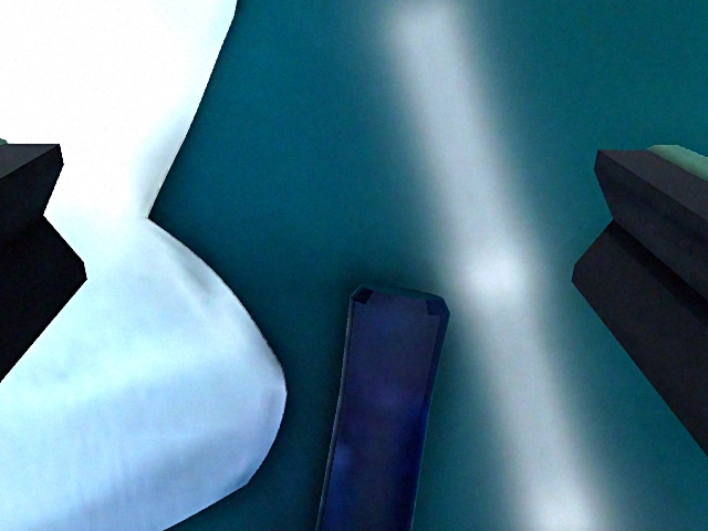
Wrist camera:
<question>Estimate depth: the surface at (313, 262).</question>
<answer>around 0.15m</answer>
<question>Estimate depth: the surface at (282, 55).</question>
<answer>around 0.14m</answer>
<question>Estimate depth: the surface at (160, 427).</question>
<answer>around 0.15m</answer>
